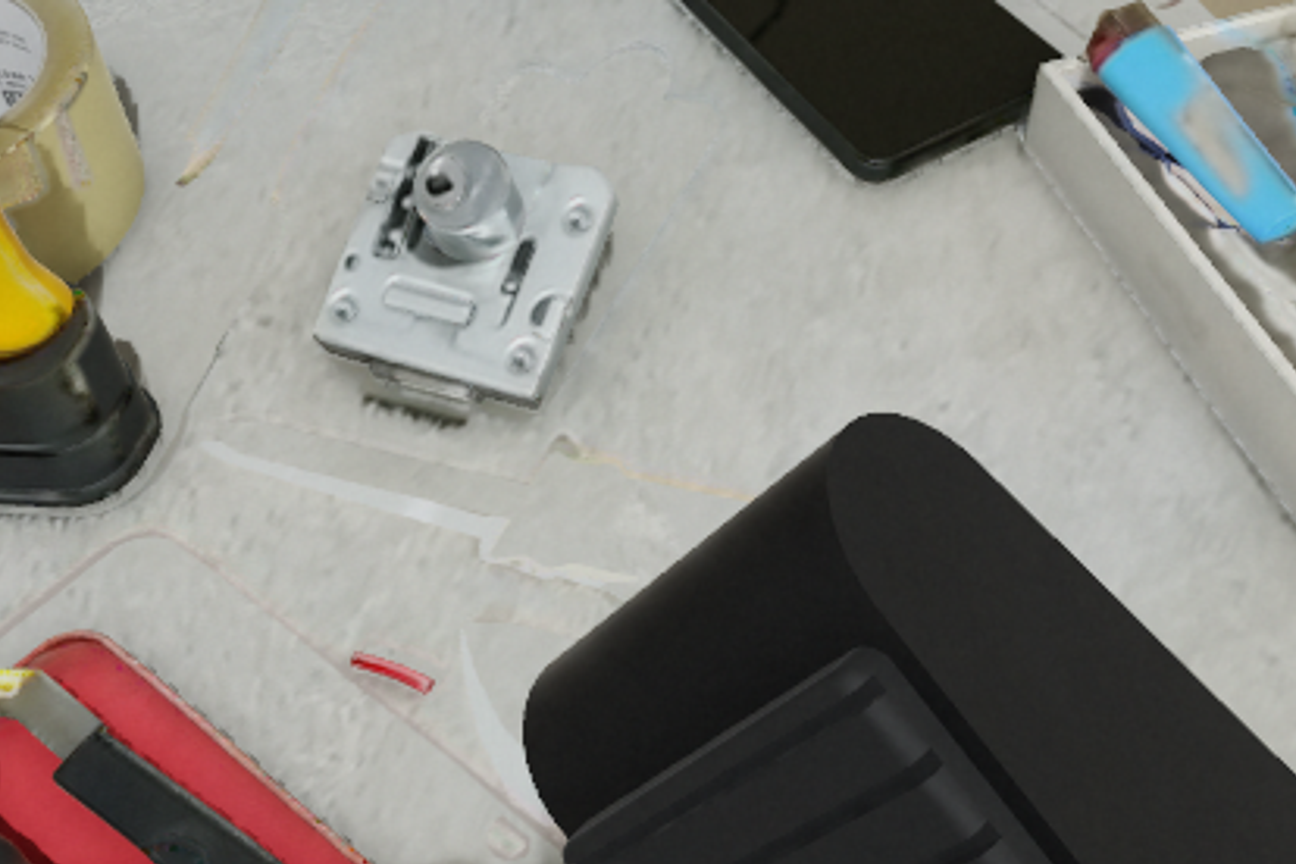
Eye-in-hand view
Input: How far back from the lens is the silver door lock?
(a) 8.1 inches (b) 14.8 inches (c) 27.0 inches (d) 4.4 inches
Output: b
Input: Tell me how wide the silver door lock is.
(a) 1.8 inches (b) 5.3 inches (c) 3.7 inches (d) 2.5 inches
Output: d
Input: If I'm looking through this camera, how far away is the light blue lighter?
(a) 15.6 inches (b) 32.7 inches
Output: a
